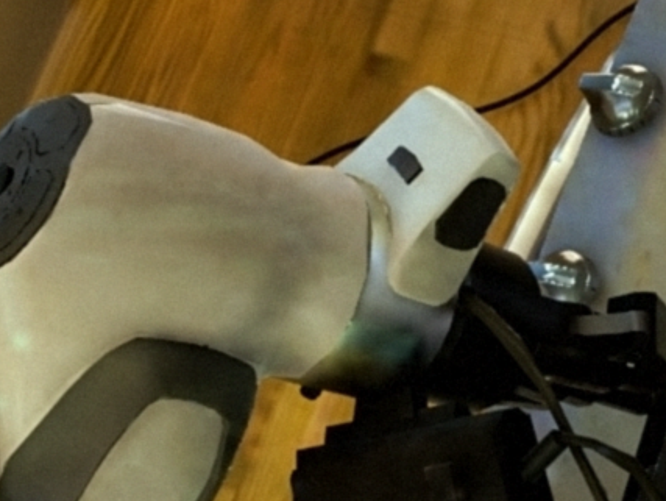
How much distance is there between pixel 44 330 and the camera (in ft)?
1.646

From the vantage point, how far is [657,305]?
0.602m

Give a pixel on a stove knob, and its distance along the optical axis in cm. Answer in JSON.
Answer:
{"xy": [619, 91], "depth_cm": 84.1}

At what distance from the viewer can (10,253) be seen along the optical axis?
485 millimetres

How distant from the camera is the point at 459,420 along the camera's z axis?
54.6 cm

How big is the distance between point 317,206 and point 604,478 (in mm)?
312

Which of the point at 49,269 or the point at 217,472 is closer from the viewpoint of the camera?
the point at 49,269

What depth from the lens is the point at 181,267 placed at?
19.68 inches

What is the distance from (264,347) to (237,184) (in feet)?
0.215

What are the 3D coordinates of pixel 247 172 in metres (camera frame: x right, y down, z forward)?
(-0.031, -0.028, 0.518)

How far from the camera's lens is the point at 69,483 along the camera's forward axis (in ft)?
1.685

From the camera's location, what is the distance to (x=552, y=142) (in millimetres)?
1859

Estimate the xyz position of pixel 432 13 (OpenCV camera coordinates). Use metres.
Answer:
(0.138, -0.327, 1.976)

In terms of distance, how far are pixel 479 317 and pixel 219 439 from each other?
4.46 inches

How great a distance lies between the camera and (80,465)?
0.511 meters

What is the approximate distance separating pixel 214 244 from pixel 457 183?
0.100 metres
